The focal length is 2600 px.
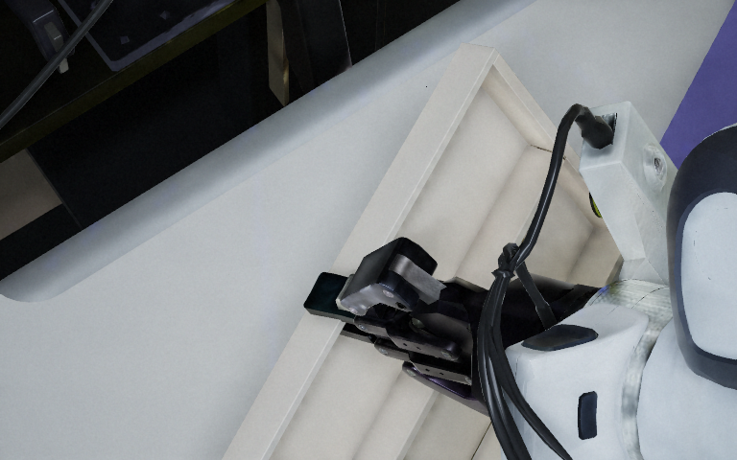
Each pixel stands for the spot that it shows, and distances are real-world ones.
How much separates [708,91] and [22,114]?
0.412 meters

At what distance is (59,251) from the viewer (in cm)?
154.3

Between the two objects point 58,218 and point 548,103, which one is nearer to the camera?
point 548,103

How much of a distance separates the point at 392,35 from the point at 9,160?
1.205 feet

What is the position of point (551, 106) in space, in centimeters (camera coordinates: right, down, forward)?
(11.0, -7.5, 157.2)

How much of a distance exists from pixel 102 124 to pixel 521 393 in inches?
46.69

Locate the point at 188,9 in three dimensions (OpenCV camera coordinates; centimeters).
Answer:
(-10.7, -13.2, 154.7)

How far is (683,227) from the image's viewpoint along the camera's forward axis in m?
1.078

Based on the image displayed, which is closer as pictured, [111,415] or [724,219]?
[724,219]

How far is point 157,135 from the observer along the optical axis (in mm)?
2239

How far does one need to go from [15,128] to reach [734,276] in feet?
1.927

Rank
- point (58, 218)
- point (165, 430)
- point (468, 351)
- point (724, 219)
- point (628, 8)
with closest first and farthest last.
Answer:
point (724, 219), point (468, 351), point (165, 430), point (628, 8), point (58, 218)

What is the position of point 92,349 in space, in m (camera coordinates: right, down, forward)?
(-0.159, 0.069, 1.503)

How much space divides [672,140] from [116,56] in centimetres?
33.6

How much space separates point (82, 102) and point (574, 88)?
0.297 m

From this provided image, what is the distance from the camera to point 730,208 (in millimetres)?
1063

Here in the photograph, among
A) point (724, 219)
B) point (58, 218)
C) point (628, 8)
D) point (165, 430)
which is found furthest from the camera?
point (58, 218)

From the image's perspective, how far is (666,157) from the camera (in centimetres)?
120.5

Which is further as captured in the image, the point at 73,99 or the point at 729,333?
the point at 73,99

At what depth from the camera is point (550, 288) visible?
47.09 inches

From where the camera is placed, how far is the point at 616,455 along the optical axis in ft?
3.750

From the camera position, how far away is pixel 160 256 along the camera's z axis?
60.14 inches

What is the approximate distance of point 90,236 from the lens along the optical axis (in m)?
1.545
